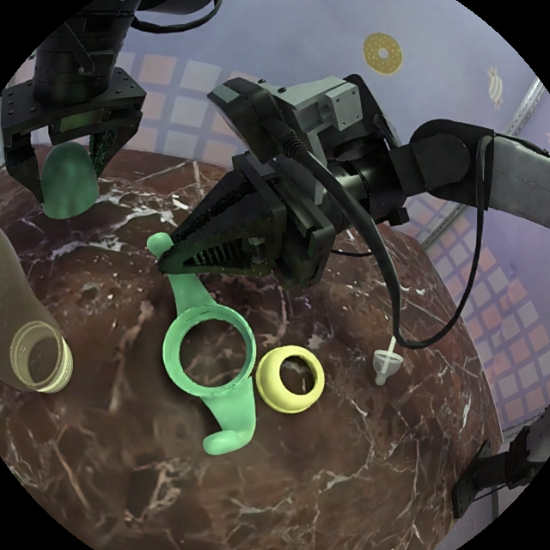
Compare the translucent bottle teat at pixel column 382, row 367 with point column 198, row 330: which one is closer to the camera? Should be point column 198, row 330.
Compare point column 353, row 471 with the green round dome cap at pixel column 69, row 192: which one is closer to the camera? Should be the green round dome cap at pixel column 69, row 192.
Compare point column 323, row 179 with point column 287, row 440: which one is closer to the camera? Should be point column 323, row 179.
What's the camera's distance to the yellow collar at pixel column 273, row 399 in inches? Roughly 6.5 inches.
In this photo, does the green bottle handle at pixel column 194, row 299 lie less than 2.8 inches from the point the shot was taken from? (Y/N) N
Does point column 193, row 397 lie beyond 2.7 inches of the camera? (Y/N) Y
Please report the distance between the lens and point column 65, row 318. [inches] Close to 5.2 inches.
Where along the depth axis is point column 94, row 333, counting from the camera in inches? Close to 5.5 inches.
